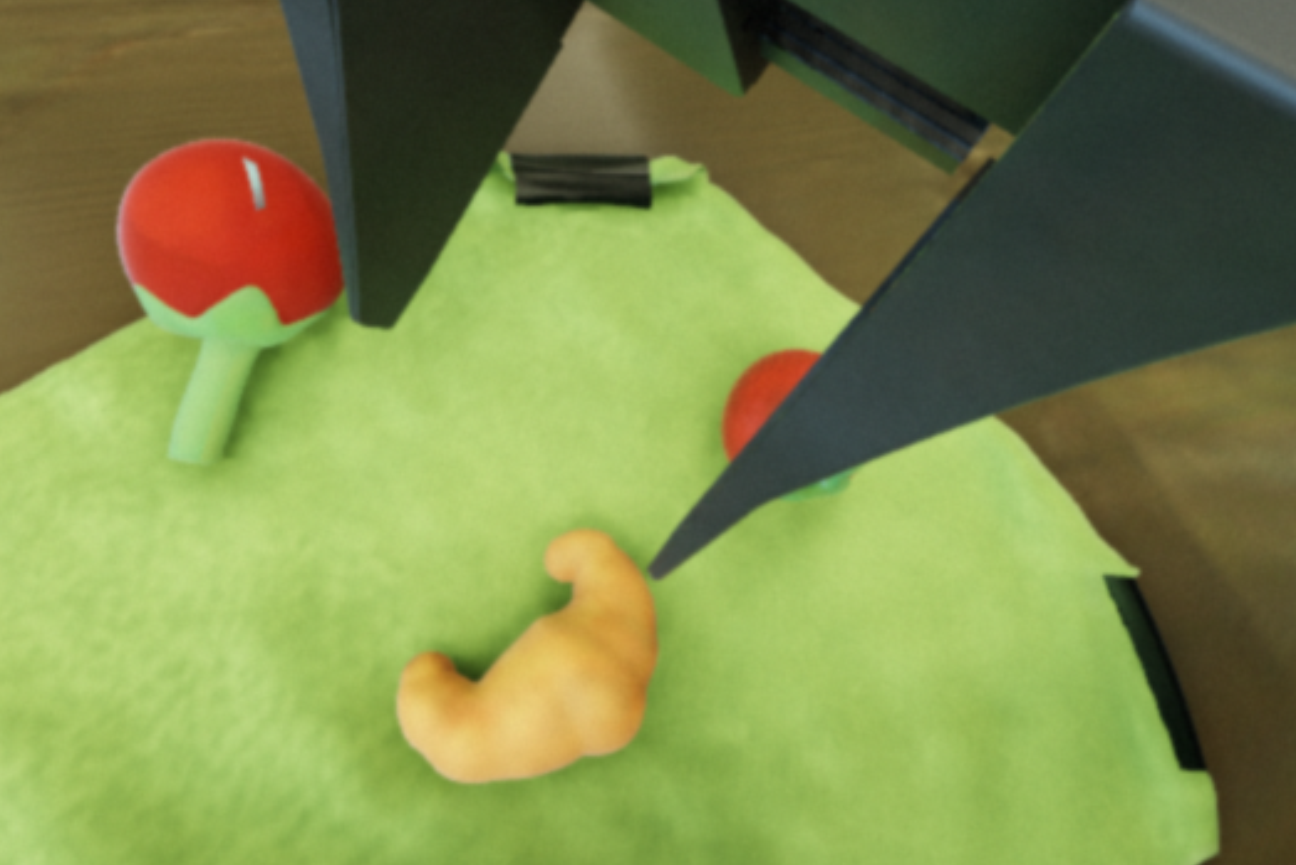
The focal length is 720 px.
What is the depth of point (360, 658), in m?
0.17
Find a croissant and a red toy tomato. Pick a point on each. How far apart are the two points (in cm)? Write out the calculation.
Croissant: at (546, 675), depth: about 14.8 cm
Red toy tomato: at (251, 224), depth: about 16.0 cm
Gap in the image plane: about 11.6 cm
Depth gap = 16.0 - 14.8 = 1.2 cm
Straight-line distance = sqrt(gap in the image plane^2 + depth gap^2) = sqrt(11.6^2 + 1.2^2) = 11.7 cm
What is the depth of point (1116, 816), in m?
0.18
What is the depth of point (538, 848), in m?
0.16
